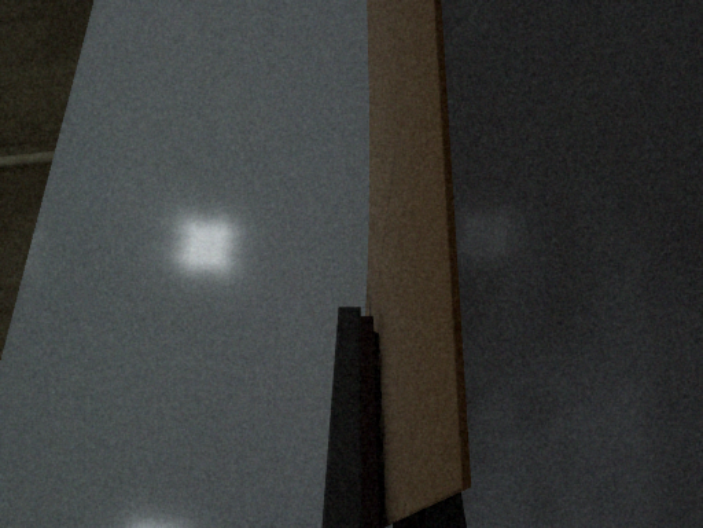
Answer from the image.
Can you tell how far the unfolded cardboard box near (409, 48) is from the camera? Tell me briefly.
That's 7.1 centimetres.
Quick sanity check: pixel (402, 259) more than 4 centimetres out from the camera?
Yes.
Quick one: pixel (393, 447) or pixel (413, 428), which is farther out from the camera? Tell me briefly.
Pixel (393, 447) is the more distant one.
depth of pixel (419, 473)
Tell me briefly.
About 6.3 centimetres.
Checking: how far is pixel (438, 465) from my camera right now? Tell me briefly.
I'd estimate 5.2 centimetres.
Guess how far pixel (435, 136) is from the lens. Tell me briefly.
The depth is 5.3 centimetres.
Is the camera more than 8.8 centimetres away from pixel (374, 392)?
Yes.
